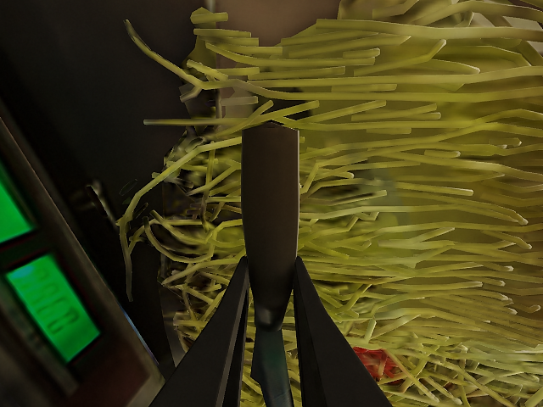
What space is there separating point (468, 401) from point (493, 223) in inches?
5.83

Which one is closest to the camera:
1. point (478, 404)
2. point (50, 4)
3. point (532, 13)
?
point (532, 13)

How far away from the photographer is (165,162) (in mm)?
151

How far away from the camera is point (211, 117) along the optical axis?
13.9cm

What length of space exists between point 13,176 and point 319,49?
0.167 metres

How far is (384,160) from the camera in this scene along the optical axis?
12.9cm

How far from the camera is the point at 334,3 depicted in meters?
0.121

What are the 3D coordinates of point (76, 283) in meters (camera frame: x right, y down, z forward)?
(-0.112, 0.046, 0.137)

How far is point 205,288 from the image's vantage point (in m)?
0.166

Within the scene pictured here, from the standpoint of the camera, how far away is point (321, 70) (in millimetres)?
117

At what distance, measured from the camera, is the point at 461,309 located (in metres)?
0.147

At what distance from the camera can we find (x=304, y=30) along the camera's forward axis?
0.393ft

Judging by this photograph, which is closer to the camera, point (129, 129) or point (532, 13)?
point (532, 13)

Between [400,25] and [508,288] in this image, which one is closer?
[400,25]

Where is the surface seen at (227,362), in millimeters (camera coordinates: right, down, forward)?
(-13, 48, 72)

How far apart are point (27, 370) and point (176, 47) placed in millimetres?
179

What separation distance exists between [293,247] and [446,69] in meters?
0.104
